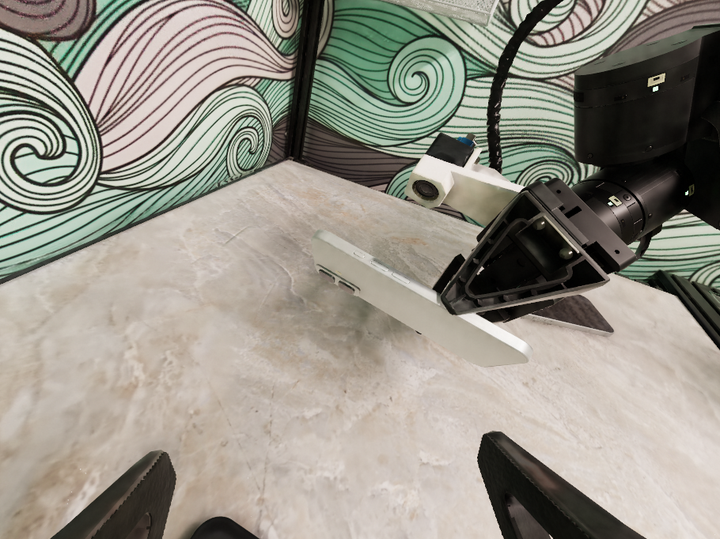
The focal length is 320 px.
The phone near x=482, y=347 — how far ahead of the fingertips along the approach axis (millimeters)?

96 mm from the fingertips.

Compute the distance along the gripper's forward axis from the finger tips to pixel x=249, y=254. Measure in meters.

Still 0.296 m.

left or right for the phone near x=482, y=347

Pretty sure it's right.

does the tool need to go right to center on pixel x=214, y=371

No.

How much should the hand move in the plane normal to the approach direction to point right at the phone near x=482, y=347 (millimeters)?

In the gripper frame, pointing the fingers straight at the phone near x=482, y=347 calls for a shift of 101 mm to the right and 37 mm down.

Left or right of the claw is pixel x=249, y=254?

Pixel x=249, y=254? left.

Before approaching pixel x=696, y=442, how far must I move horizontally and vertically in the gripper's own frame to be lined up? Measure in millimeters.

The sideways and vertical offset from the gripper's axis to pixel x=696, y=442 is 335 mm to the right and 165 mm down.

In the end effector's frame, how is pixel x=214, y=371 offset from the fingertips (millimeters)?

The hand-frame displacement from the fingertips to pixel x=214, y=371 is 81 mm to the left, 86 mm down and 136 mm forward.

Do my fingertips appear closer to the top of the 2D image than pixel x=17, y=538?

Yes.

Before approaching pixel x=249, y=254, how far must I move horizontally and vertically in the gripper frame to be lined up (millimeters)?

To line the gripper up with pixel x=249, y=254 in its own frame, it should move 79 mm to the left and 48 mm down.

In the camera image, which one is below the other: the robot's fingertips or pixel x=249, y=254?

In the camera image, the robot's fingertips are below pixel x=249, y=254.

